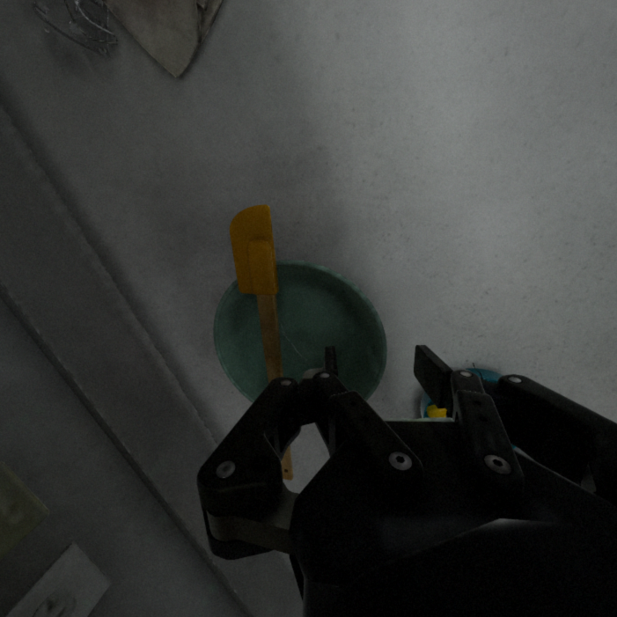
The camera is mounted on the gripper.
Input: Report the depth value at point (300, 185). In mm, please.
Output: 271 millimetres.
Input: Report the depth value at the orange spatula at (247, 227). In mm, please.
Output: 202 millimetres.
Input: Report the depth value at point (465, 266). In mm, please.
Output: 258 millimetres.
